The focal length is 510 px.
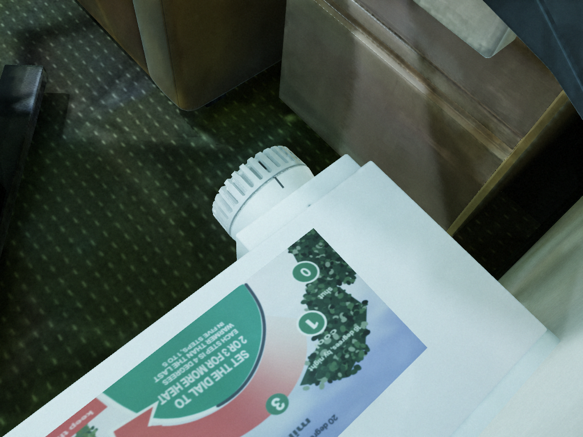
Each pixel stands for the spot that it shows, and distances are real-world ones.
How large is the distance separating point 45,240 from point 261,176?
72.0cm

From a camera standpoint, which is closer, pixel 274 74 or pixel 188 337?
pixel 188 337

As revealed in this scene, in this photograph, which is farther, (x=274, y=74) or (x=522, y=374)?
(x=274, y=74)

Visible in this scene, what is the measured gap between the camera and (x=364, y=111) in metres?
0.754

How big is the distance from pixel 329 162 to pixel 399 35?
0.390 m

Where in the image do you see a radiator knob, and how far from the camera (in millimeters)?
[281, 162], 279 millimeters

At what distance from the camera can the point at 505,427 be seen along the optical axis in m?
0.196

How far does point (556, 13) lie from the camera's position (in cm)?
11.8

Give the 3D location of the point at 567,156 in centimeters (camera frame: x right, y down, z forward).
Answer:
(56.0, -12.5, 104.4)

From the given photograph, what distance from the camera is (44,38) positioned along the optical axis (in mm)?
1067

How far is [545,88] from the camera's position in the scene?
500 mm

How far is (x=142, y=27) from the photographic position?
814 mm

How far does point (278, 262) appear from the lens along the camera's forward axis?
23.9cm

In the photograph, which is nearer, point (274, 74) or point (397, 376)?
point (397, 376)

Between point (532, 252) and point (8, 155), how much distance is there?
0.830 meters

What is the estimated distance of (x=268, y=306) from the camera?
0.229m

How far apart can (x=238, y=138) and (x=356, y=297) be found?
78.9cm

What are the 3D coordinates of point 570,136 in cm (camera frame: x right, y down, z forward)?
(57.9, -17.1, 106.8)
